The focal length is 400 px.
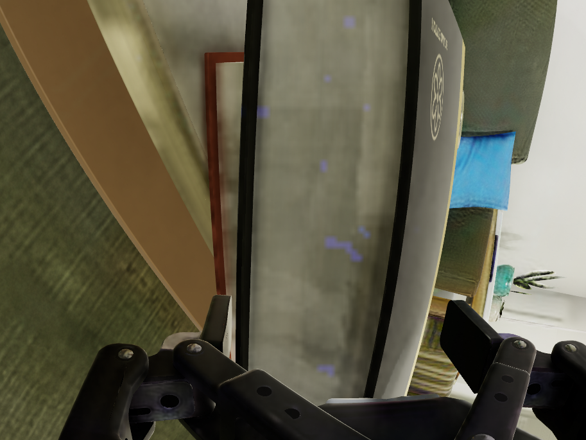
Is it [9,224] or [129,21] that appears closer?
[129,21]

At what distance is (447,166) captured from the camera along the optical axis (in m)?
0.163

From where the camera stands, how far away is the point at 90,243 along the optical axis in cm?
61.1

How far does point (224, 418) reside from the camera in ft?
0.284

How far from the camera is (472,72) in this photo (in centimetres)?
118.6

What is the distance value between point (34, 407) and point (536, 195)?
6.654 ft

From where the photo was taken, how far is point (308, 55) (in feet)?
0.312

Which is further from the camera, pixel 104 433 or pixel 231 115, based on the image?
pixel 231 115

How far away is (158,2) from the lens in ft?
0.380

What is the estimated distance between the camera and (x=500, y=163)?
4.245 ft

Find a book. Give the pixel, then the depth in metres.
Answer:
(389,104), 0.089 metres

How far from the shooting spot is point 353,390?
0.113 metres

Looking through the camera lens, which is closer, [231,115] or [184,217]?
[231,115]

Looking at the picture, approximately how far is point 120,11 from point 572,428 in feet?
0.629

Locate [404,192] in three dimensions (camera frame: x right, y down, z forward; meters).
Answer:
(0.025, -0.006, 0.089)

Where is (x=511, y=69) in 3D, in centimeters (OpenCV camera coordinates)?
(72.9, -48.8, 113.8)

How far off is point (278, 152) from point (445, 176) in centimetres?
8.8

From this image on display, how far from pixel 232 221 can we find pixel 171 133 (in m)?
0.046
